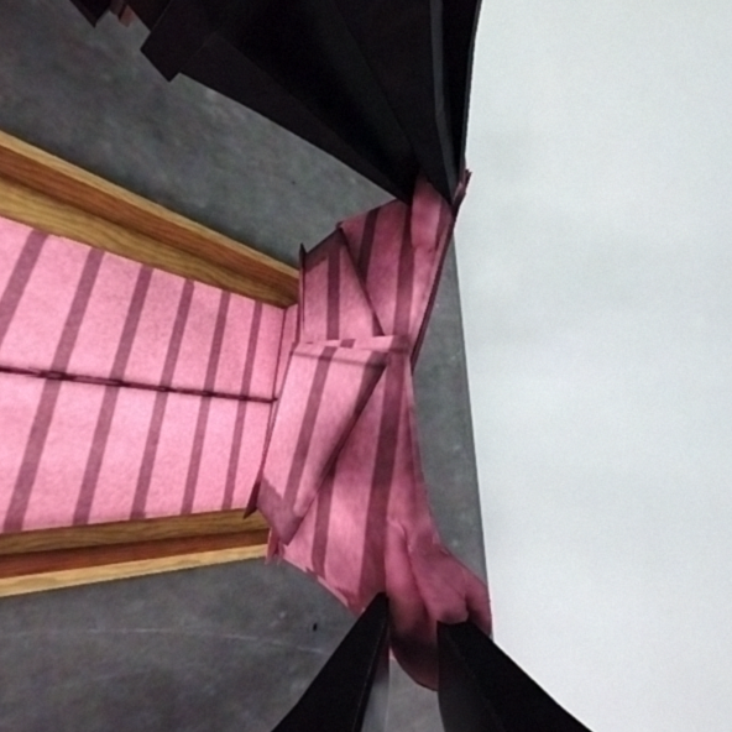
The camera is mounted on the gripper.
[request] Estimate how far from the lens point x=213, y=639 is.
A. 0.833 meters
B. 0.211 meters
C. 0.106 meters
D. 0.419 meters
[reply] B. 0.211 meters
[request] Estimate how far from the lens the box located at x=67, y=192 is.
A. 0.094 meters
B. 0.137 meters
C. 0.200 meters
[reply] C. 0.200 meters
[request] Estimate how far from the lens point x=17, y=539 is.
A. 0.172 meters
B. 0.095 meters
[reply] A. 0.172 meters
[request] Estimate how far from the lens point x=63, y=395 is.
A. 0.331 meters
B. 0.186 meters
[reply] B. 0.186 meters
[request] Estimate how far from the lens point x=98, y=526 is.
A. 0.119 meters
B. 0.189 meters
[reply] B. 0.189 meters
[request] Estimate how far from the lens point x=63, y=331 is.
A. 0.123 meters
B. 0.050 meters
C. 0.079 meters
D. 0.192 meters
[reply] D. 0.192 meters
